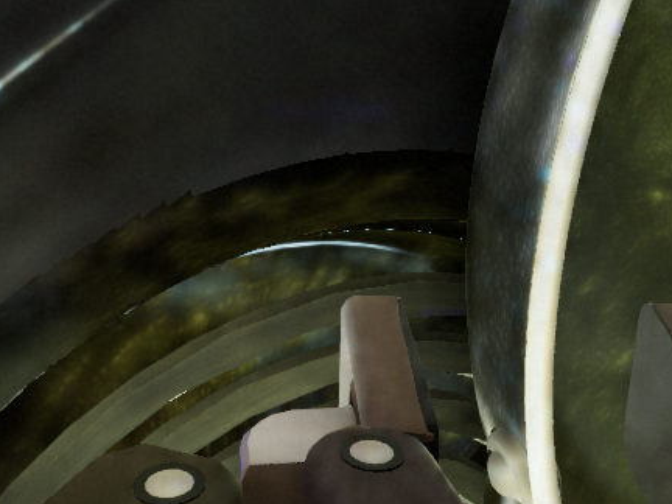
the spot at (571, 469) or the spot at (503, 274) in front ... spot at (503, 274)
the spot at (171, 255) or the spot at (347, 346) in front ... spot at (347, 346)
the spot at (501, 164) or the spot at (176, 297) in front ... spot at (501, 164)
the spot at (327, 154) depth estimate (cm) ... 23.7
